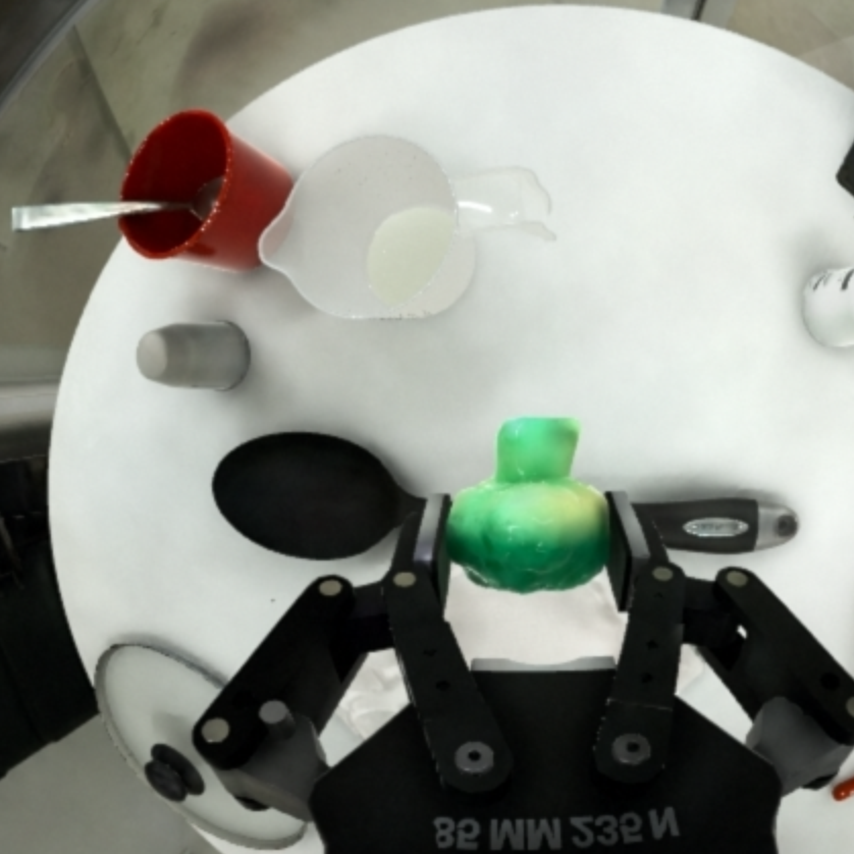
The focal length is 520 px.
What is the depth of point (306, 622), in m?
0.104
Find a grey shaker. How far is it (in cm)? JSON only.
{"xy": [176, 353], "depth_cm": 24.6}
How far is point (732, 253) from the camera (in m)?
0.270
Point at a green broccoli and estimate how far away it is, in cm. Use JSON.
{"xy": [486, 524], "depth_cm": 14.0}
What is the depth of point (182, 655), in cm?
33.0
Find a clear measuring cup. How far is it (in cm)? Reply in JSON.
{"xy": [361, 263], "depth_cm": 29.3}
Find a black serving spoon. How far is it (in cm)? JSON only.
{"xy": [361, 506], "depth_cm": 29.7}
